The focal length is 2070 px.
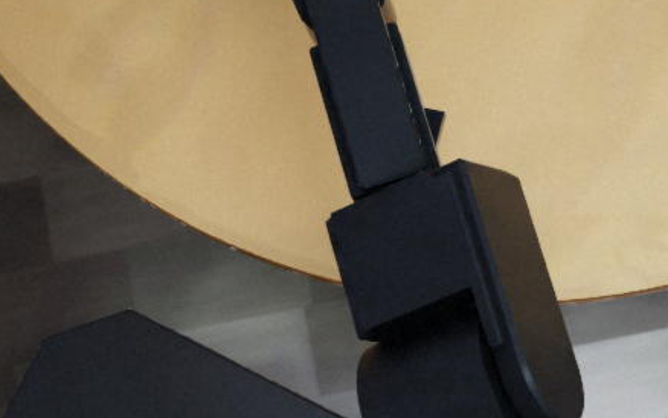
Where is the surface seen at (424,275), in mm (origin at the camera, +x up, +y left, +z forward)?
(-39, -53, 1205)

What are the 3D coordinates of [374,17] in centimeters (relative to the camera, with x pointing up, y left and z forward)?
(11.7, -2.5, 125.9)

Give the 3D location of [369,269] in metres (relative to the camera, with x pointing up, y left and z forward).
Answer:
(-0.036, -0.021, 1.224)

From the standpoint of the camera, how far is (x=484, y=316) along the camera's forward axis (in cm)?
118.2

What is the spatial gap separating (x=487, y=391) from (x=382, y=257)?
108mm

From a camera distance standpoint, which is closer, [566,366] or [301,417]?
[566,366]

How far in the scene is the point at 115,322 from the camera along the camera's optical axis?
1980 millimetres

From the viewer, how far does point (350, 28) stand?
1.260 meters

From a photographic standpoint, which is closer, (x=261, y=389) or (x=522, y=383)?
(x=522, y=383)

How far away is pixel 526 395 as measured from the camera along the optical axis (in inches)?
46.12

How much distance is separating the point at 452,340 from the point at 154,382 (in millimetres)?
818

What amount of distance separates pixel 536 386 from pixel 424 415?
0.221 feet

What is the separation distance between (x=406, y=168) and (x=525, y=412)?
0.164 metres

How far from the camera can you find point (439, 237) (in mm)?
1203

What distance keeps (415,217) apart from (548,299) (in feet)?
0.318

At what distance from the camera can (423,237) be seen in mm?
1208

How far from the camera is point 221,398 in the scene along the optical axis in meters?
1.960

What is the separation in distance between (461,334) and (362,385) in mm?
70

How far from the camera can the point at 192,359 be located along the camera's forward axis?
1.968 metres

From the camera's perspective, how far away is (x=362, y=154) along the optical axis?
1.238 meters

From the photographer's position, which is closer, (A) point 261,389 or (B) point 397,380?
(B) point 397,380
